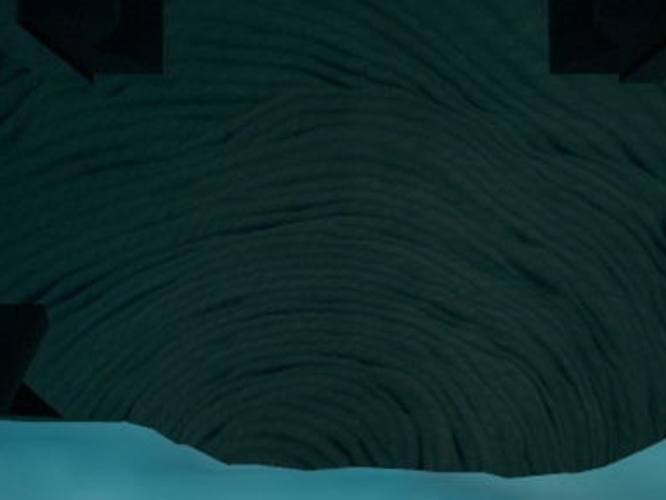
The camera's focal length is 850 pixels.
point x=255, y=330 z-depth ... 7.8in.
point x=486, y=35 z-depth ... 5.0in.
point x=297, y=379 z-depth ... 8.5in.
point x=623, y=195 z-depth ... 5.5in.
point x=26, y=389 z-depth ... 3.5in.
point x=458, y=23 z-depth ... 5.0in.
